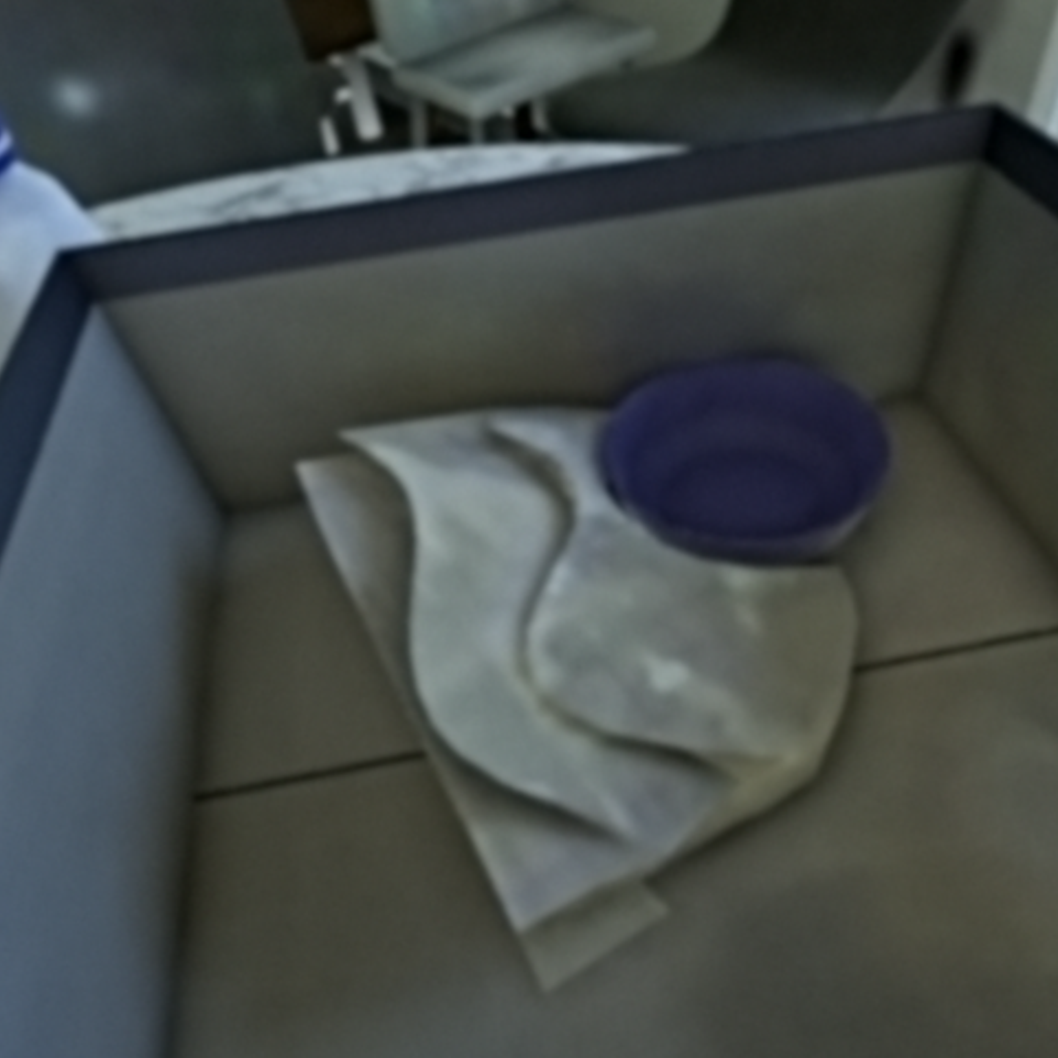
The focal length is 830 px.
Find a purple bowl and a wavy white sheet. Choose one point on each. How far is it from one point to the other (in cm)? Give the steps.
Purple bowl: pixel (687, 476), depth ≈ 32.0 cm
Wavy white sheet: pixel (456, 568), depth ≈ 22.3 cm
Offset across the image ≈ 8.3 cm
Depth offset = 32.0 - 22.3 = 9.7 cm
Total distance = √(offset across the image² + depth offset²) = √(8.3² + 9.7²) = 12.8 cm
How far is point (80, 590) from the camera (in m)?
0.215
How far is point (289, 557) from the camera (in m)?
0.314
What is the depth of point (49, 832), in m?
0.181
